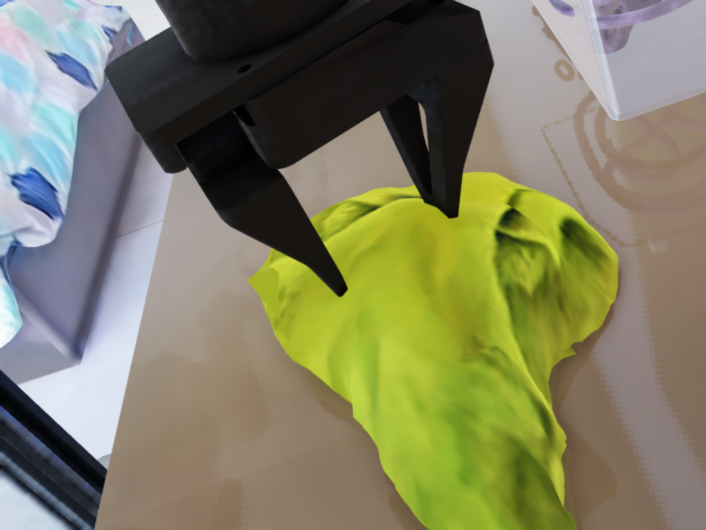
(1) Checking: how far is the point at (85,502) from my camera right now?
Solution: 90.4 centimetres
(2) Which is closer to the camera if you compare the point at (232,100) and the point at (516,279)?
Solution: the point at (232,100)
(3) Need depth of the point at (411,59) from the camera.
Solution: 19.8 centimetres
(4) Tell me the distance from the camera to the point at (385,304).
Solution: 24.0 centimetres
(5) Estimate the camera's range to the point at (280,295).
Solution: 27.8 centimetres
